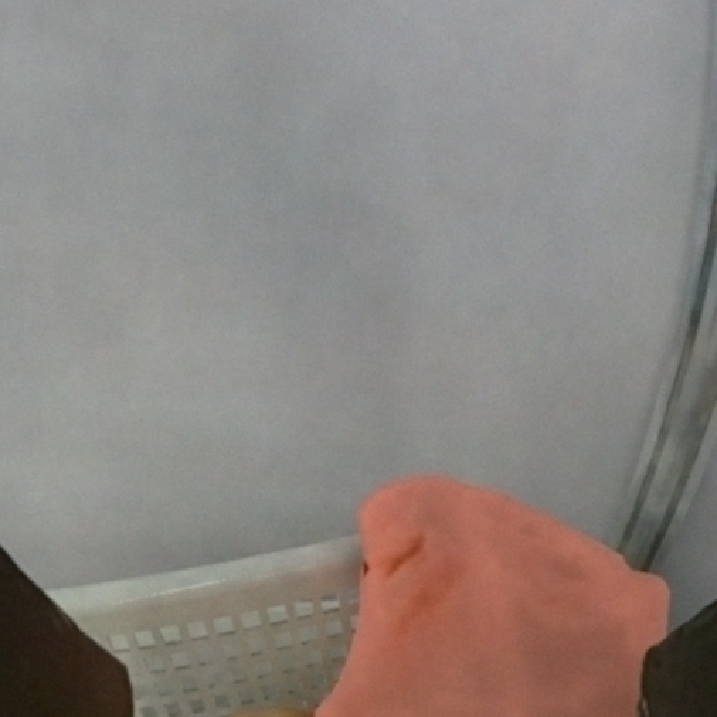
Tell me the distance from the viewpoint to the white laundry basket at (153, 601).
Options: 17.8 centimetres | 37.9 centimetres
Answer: 17.8 centimetres
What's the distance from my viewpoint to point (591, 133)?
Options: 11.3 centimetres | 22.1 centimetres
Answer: 22.1 centimetres
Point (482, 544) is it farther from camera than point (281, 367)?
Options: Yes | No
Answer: No
